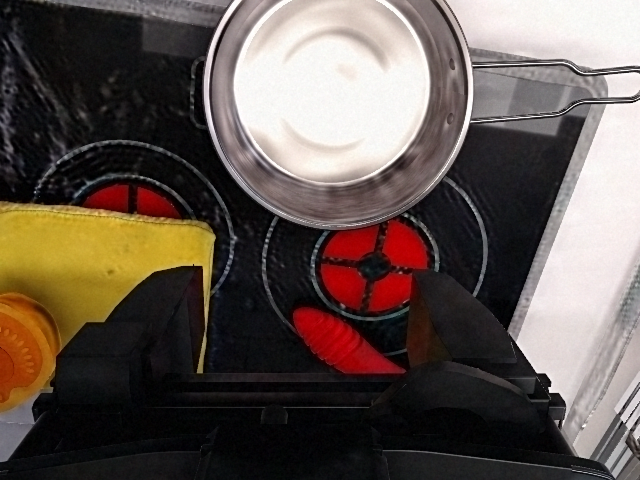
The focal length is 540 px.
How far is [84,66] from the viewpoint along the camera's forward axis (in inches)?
8.45

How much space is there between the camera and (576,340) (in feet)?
0.94

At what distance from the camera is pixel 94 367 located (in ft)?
0.31

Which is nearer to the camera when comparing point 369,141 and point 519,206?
point 369,141

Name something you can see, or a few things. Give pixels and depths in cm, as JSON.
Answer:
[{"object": "silver metal pot", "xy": [360, 141], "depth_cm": 22.6}, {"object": "red handled spoon", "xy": [337, 344], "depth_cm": 26.0}]

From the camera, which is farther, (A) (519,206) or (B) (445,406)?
(A) (519,206)

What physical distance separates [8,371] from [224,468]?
19.7 cm

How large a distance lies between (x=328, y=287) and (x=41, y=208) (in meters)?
0.13

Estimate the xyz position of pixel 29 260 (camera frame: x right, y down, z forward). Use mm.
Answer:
(-131, 9, 243)

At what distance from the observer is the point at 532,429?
0.09 meters

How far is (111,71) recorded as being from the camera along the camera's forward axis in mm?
216

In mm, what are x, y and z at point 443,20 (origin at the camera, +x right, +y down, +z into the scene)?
(42, -75, 186)

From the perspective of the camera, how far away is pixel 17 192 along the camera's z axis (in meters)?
0.24

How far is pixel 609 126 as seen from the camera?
0.775ft

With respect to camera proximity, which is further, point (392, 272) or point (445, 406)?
point (392, 272)

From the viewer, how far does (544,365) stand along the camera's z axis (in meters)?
0.29

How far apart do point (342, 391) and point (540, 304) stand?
0.657 ft

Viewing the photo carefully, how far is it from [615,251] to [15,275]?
283 mm
